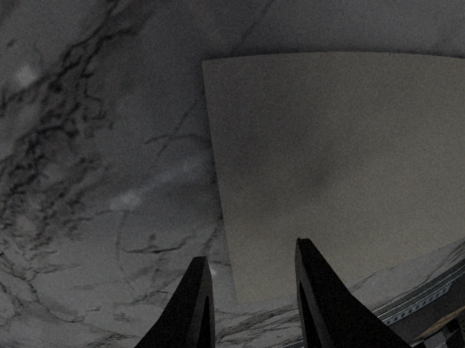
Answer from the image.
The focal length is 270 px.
lateral offset of the folded letter near (x=362, y=170) from the gripper fingers? In mm, please.
Answer:
right by 49
Which direction, left or right, aligns the end effector with the spot at (x=31, y=144)?
Answer:
left
How far must the arm move sideways so the gripper is aligned with the spot at (x=447, y=0)? In mm, please.
Answer:
right by 77
